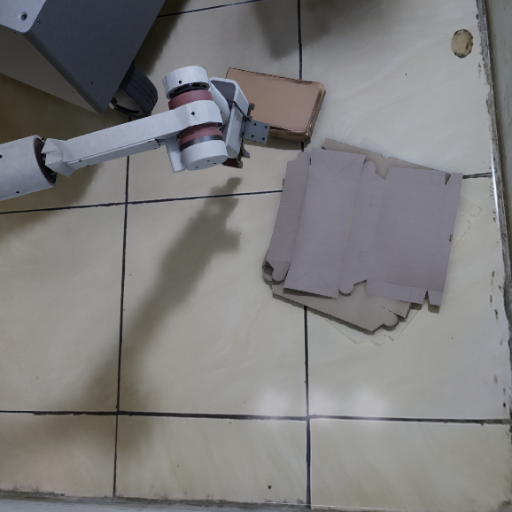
Q1. What's the actual width of the cardboard sheet seen at x=415, y=206? Answer in a sentence.
A1. The width of the cardboard sheet seen at x=415, y=206 is about 290 mm.

Q2. Tell me how far into the scene the cardboard sheet seen at x=415, y=206 sits, measured from the camera. Answer in a sentence.
A2. The cardboard sheet seen at x=415, y=206 is at a depth of 838 mm.

